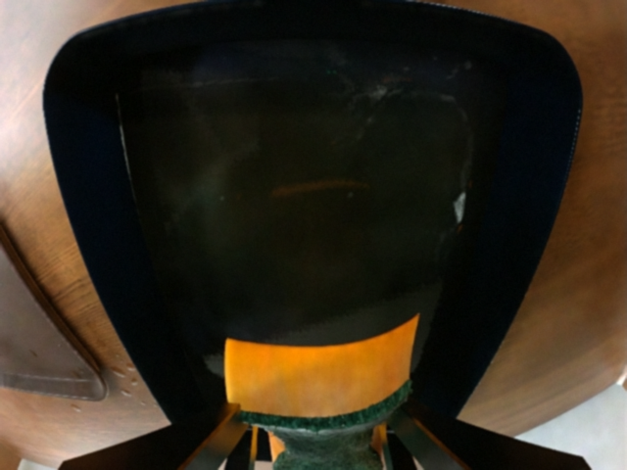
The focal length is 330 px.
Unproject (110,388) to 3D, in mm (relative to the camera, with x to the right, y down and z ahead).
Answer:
(-189, 142, 238)

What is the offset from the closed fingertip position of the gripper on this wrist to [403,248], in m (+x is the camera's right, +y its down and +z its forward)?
(0.041, -0.054, 0.044)

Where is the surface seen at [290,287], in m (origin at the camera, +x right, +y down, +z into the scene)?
(-0.012, 0.026, 0.162)

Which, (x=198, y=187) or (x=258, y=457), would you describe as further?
(x=258, y=457)

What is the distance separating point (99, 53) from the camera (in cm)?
8.7

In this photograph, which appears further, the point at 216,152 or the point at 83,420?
the point at 83,420

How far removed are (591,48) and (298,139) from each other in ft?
0.512

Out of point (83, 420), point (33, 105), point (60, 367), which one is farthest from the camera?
point (83, 420)

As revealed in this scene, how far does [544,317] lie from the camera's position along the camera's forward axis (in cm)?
18.8

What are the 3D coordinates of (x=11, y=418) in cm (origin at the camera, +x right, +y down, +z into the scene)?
(-59.6, 36.2, 36.8)

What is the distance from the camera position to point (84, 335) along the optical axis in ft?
0.659

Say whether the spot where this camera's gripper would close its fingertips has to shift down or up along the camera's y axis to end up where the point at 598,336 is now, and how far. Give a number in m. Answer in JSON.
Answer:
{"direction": "down", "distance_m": 0.032}

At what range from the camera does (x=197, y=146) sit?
126 mm

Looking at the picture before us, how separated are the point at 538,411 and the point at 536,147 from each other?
33.1cm

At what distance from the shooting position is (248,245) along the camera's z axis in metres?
0.150

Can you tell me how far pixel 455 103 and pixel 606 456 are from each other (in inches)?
17.04

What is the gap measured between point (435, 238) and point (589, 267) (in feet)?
0.439

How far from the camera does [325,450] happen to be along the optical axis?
0.102 meters

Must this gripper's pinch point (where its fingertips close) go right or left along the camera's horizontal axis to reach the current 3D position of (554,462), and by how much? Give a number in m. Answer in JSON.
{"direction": "right", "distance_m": 0.038}

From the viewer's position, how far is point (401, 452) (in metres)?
0.085

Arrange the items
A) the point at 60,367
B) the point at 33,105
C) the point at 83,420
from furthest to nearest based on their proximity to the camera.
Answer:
1. the point at 83,420
2. the point at 60,367
3. the point at 33,105

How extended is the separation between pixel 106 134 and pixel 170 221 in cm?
5.1

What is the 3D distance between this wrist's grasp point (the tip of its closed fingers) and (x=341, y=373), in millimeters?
30

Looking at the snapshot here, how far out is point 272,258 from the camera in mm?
154

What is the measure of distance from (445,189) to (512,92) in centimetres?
5.3

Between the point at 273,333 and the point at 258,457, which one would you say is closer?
the point at 273,333

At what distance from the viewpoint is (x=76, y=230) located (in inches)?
4.09
